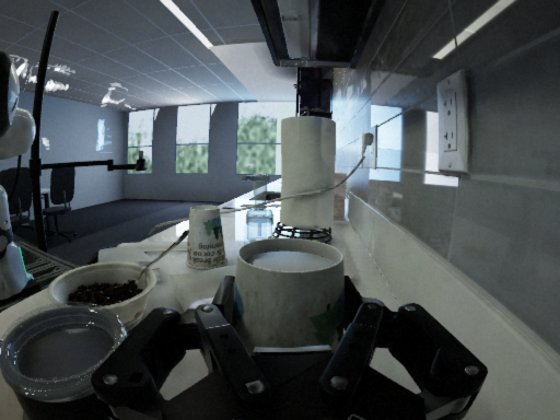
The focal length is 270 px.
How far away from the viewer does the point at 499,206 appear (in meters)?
0.186

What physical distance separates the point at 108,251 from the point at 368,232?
630 mm

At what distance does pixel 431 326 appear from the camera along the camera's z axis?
99 millimetres

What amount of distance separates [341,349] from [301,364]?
16mm

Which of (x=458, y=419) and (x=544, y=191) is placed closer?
(x=458, y=419)

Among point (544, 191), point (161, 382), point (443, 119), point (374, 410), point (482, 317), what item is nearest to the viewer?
point (374, 410)

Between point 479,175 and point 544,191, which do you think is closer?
point 544,191

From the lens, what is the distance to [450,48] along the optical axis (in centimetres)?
24.8

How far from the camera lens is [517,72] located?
5.57 inches

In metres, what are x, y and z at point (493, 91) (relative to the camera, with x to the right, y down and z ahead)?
(0.195, -0.108, 0.180)

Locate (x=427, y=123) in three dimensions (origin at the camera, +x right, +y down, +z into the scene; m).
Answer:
(0.214, -0.126, 0.346)

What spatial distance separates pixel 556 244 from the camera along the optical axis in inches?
4.49

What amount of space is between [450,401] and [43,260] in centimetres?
93.0

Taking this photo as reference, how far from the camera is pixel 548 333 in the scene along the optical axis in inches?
4.16

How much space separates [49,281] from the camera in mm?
494

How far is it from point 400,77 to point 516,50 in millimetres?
339

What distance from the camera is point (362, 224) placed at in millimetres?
786
